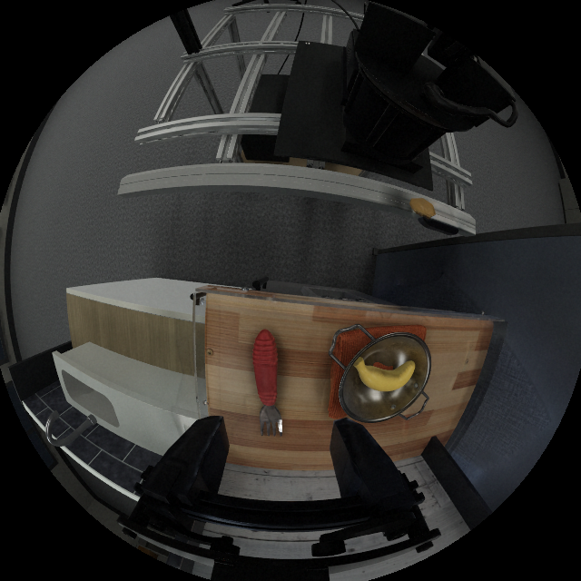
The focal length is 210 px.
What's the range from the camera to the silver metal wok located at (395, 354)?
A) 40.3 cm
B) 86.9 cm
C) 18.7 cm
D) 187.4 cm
C
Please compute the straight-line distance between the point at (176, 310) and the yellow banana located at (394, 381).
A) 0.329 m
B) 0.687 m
A
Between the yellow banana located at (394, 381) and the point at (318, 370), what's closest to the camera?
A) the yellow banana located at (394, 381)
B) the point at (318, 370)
A
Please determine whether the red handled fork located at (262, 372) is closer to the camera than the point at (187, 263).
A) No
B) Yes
B
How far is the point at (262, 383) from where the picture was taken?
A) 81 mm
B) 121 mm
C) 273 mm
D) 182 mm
D
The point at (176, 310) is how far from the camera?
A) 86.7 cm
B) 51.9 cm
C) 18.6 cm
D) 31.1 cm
D
